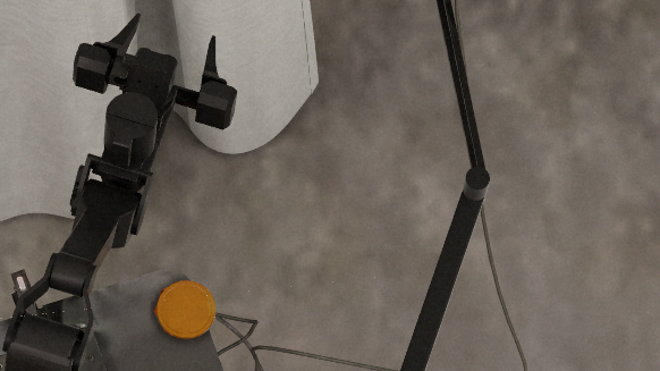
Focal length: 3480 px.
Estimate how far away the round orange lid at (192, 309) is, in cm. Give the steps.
Physical size: about 6.8 cm
Edge pixels: (156, 309), (215, 309)
Size in the image = 215 - 156 = 59 px
Depth = focal length * physical size / size in the image = 3480 * 6.8 / 59 = 401.1 cm
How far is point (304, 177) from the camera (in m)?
4.967
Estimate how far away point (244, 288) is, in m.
4.910
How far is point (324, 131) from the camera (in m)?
4.991
